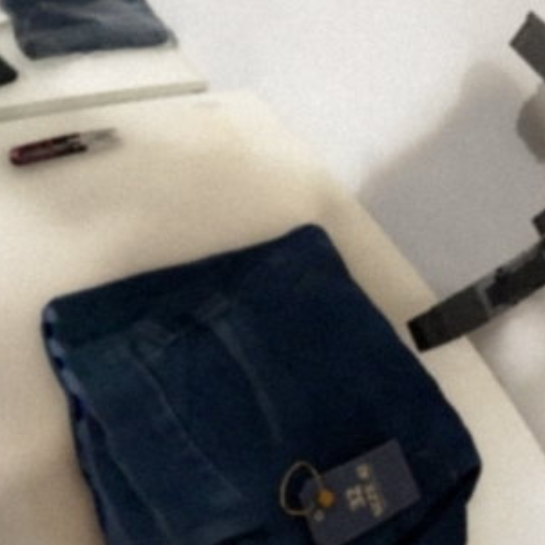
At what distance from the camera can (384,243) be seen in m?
0.47

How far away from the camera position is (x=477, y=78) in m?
0.35

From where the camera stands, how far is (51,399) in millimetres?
250

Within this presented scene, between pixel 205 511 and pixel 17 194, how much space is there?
289mm

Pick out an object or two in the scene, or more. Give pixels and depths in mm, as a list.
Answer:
- dark denim jeans [209,451]: 252 mm
- blue-grey jeans [44,20]: 524 mm

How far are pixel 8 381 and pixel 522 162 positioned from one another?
44.5 cm

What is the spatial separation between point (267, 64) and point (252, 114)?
8.6cm

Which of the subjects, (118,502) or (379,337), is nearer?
(118,502)

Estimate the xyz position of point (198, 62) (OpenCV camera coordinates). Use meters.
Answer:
(-0.110, -0.338, 0.642)

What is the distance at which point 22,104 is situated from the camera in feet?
1.49

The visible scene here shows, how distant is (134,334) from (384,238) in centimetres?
30.0

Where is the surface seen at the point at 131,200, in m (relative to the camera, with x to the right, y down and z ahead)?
(-0.124, -0.063, 0.368)

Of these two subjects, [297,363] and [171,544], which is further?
[297,363]

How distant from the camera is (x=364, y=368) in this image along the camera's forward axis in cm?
32.8

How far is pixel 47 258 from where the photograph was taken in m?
0.30

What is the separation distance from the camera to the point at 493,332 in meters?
0.43

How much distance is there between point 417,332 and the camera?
1.034ft

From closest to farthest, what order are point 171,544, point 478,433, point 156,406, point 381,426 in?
point 171,544
point 156,406
point 381,426
point 478,433
